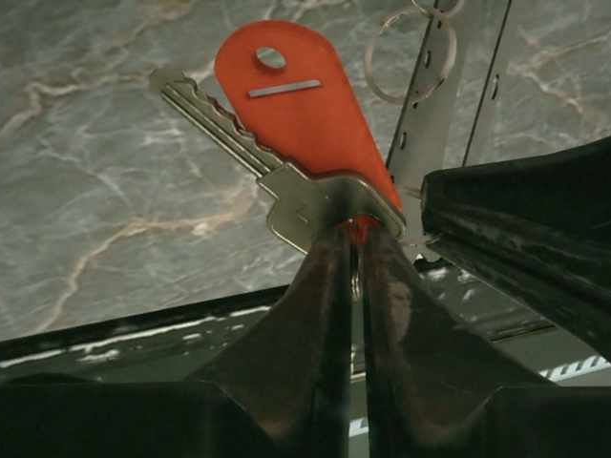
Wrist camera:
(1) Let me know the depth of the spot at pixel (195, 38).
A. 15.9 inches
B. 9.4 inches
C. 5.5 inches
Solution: B. 9.4 inches
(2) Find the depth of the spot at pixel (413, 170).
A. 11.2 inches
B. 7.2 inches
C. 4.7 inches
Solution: B. 7.2 inches
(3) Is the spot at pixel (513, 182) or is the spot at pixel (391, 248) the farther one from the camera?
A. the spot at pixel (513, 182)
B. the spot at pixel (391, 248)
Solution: A. the spot at pixel (513, 182)
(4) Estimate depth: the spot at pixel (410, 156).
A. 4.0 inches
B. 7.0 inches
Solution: B. 7.0 inches
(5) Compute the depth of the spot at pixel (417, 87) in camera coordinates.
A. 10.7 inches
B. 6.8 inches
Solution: B. 6.8 inches
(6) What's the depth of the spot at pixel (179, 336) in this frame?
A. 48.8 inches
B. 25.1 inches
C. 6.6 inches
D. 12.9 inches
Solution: D. 12.9 inches
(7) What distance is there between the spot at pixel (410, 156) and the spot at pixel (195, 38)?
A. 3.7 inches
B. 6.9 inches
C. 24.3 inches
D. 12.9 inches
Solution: A. 3.7 inches
